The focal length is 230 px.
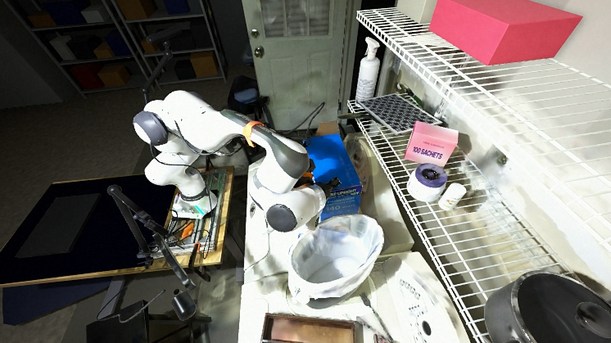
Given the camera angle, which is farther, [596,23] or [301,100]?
[301,100]

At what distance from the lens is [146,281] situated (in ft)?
5.828

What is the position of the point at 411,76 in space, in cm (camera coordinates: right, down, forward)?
(52.2, -46.6, 114.7)

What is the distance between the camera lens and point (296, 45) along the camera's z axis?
2.011 meters

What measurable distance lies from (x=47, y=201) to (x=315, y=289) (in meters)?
1.672

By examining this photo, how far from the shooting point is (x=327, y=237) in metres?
0.803

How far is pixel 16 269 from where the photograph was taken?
108.9 centimetres

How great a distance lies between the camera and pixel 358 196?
0.876 meters

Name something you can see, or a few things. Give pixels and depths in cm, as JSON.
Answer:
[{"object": "trash can", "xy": [326, 278], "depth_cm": 86.7}, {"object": "white jar", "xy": [417, 187], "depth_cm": 71.2}, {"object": "dark grey rectangular slab", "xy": [57, 229], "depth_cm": 119.3}, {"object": "white tall bottle", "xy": [363, 92], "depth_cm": 104.6}, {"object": "box", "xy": [482, 38], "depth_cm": 53.9}]

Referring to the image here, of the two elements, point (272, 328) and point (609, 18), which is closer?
point (609, 18)

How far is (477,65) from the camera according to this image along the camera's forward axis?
2.547ft

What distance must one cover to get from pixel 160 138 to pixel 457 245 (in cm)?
118.9

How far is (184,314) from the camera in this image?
1.428 feet

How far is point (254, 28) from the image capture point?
1912mm

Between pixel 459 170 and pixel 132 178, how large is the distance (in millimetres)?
1743

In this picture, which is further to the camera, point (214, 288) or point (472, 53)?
point (214, 288)

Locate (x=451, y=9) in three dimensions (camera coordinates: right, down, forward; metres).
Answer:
(0.383, -0.424, 0.612)

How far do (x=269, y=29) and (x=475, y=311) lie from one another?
2218mm
